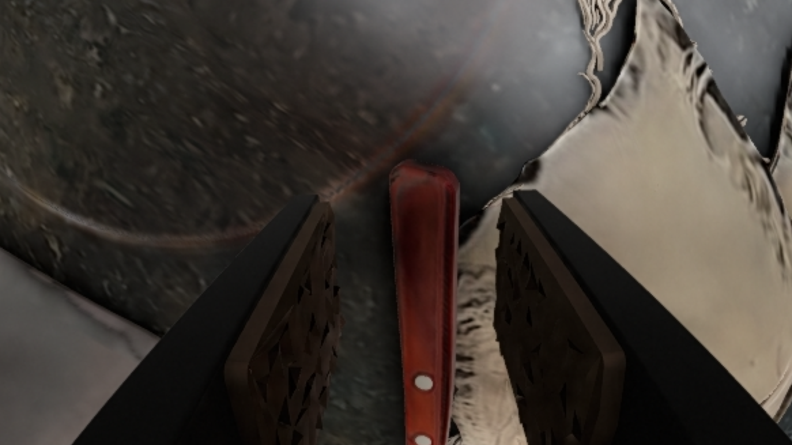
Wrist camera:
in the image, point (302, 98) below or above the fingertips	above
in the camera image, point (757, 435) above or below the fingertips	below
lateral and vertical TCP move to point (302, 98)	left 3 cm, up 2 cm
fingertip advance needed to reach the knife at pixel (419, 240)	4 cm
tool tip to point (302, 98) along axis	5 cm
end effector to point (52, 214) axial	5 cm
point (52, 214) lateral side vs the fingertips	left
